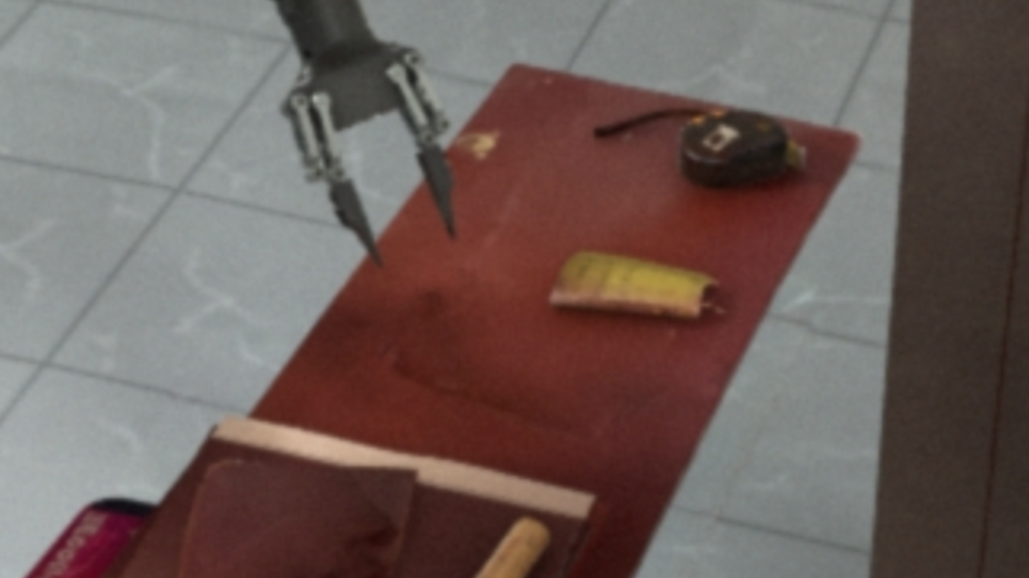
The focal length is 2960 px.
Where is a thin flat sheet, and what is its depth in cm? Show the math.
Position in the image: (238, 554)
Opposite edges: (188, 525), (396, 559)
Size in pixels = √((396 − 188)² + (559 − 525)²) = 211 px
True size ≈ 13.7 cm
Depth = focal length × true size ÷ size in pixels = 2960 × 13.7 ÷ 211 = 192.2 cm
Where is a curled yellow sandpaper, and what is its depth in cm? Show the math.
Position in the image: (672, 289)
Opposite edges: (556, 278), (702, 294)
Size in pixels = √((702 − 556)² + (294 − 278)²) = 147 px
True size ≈ 10.4 cm
Depth = focal length × true size ÷ size in pixels = 2960 × 10.4 ÷ 147 = 209.4 cm
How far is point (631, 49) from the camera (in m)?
3.729
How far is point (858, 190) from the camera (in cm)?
347.5
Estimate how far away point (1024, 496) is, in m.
2.588
